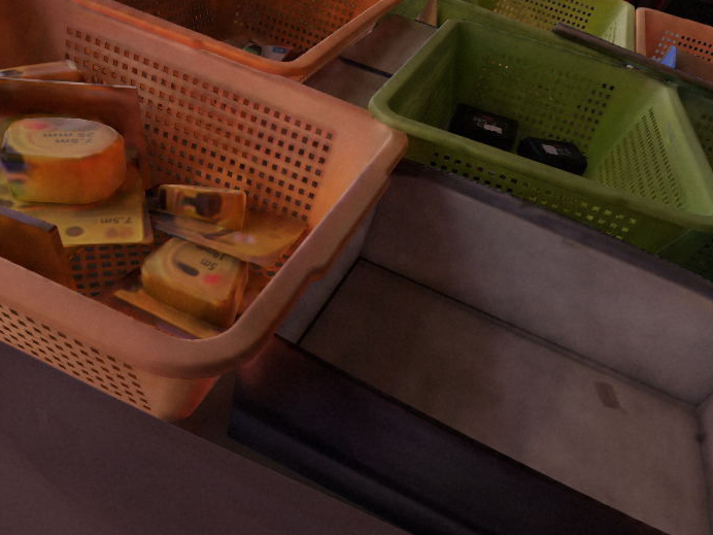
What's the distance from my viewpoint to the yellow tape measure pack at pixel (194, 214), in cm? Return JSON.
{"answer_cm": 40.9}

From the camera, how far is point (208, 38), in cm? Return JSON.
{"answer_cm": 43.0}

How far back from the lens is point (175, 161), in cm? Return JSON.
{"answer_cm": 46.6}

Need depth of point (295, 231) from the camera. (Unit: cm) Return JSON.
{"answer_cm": 43.2}

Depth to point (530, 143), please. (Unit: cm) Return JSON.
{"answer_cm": 64.5}

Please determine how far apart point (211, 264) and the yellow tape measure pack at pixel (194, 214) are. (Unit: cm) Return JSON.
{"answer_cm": 5.7}

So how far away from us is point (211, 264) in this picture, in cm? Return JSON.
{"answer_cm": 37.5}

